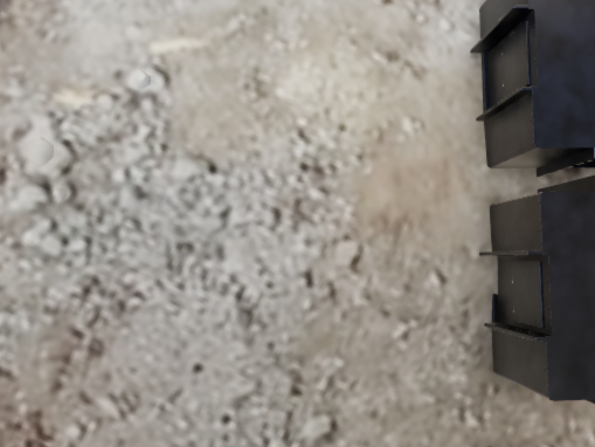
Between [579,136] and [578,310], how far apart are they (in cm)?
5.4

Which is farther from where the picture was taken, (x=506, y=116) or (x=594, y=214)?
(x=506, y=116)

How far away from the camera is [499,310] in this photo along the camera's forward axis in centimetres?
23.7

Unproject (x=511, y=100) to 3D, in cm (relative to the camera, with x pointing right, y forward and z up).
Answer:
(7.1, 21.1, 4.1)

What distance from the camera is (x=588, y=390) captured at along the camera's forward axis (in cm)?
19.5

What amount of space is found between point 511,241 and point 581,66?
6.1cm

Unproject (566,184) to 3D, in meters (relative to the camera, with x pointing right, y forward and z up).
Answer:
(0.092, 0.220, 0.013)

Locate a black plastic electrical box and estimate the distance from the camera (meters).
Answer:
(585, 236), 0.198 meters

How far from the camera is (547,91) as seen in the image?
20.0 cm

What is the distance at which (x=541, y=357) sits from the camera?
0.198 meters

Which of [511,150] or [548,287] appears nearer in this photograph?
[548,287]

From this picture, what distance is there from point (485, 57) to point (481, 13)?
0.018 meters

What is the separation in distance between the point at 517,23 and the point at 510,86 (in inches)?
0.80

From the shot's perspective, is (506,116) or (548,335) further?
(506,116)

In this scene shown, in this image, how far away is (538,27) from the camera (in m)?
0.201

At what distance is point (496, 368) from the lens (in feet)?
0.775

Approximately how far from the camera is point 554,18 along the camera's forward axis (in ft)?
0.661

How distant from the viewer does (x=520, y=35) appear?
21.0 centimetres
